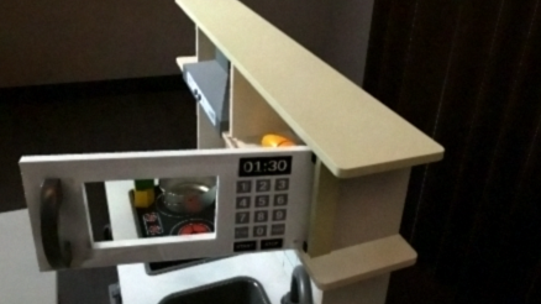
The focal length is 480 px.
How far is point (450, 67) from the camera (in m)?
1.454
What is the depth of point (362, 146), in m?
0.465
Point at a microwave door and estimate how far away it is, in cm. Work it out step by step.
Pixel: (68, 204)
Edges: (28, 214), (311, 203)
Size in the image = √((311 − 28)² + (214 − 203)²) = 283 px
True size ≈ 26.3 cm
Depth = focal length × true size / size in the image = 480 × 26.3 / 283 = 44.6 cm
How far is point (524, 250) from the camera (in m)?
1.333
